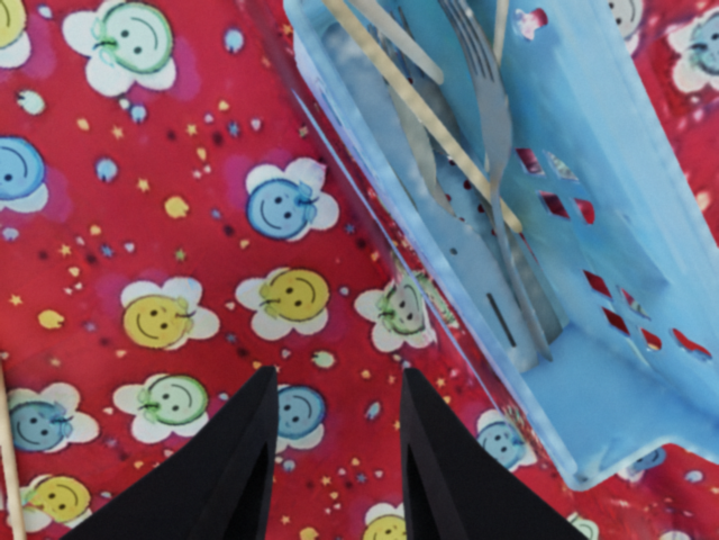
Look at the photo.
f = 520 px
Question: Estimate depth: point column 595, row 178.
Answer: Its depth is about 6.5 inches.

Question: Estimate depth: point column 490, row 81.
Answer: Its depth is about 7.1 inches.

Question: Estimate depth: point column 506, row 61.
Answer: Its depth is about 6.7 inches.

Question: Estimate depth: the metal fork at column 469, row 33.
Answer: Its depth is about 6.9 inches.

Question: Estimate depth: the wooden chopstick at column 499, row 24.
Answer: Its depth is about 6.2 inches.

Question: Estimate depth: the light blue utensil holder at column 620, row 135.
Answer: Its depth is about 5.5 inches.

